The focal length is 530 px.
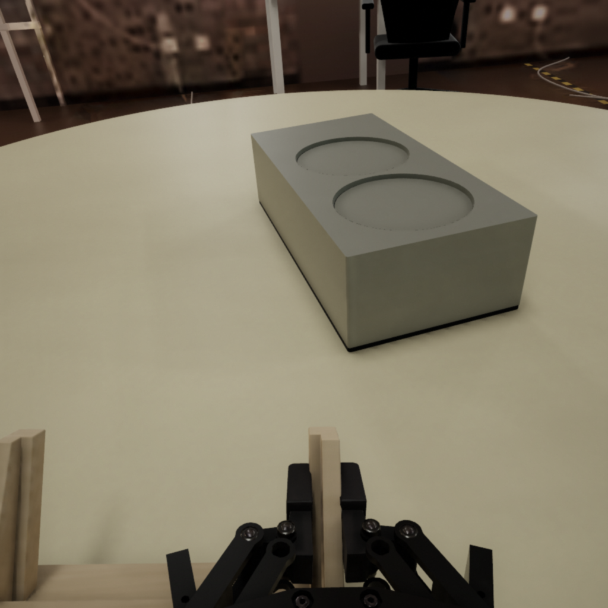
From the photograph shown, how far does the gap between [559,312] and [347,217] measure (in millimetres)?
150

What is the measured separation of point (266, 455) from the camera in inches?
10.25

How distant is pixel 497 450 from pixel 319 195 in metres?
0.192

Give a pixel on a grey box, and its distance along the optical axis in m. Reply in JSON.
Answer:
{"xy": [331, 182], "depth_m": 0.370}

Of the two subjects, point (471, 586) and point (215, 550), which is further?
point (215, 550)

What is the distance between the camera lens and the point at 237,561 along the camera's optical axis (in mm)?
135

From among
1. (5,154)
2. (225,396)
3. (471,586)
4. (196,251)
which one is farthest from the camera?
(5,154)

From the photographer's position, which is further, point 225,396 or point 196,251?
point 196,251

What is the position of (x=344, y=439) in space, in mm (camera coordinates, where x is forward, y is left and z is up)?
(265, -20, -68)

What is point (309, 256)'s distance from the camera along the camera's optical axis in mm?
361

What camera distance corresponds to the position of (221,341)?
0.338 m

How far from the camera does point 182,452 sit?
0.869 ft

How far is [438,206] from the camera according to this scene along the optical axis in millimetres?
334

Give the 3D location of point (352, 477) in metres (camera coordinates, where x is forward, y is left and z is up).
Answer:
(0.164, -0.015, -0.054)

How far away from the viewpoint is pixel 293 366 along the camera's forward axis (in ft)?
1.028

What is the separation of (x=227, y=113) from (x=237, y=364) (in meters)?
0.586

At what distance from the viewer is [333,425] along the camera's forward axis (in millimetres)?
273
